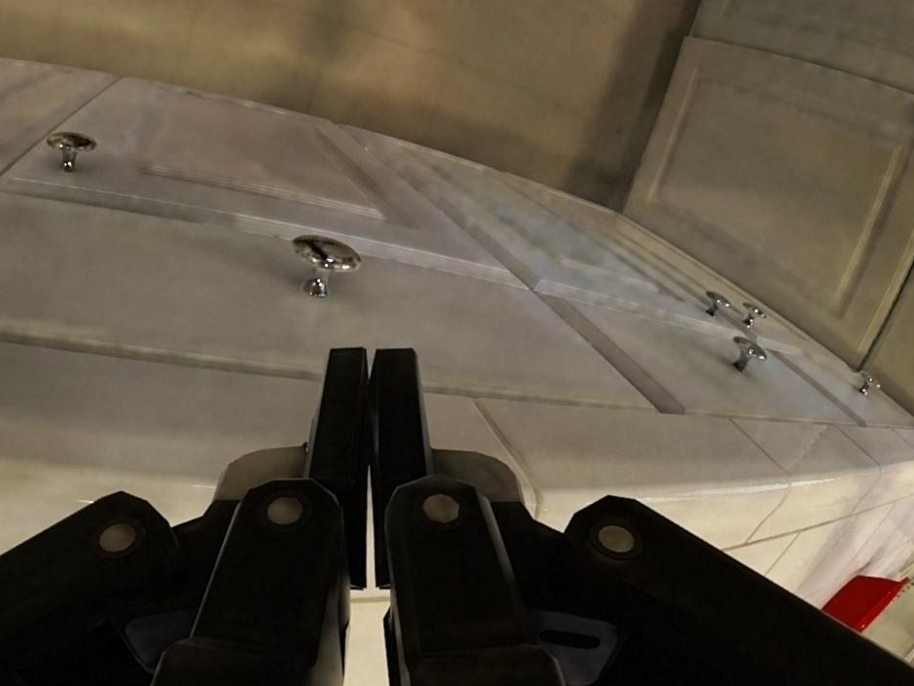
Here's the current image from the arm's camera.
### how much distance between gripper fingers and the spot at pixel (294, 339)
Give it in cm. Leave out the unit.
10.7

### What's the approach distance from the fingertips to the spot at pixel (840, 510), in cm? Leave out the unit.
10.8

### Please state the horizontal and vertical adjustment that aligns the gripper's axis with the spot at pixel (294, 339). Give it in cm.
left 3.0, down 3.9

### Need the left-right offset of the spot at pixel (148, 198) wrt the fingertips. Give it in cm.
left 12.6

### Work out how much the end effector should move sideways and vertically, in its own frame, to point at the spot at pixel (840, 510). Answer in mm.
right 289, down 166

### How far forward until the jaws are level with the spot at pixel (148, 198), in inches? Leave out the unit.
8.2

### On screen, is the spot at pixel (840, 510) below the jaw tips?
yes

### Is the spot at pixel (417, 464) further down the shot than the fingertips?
yes

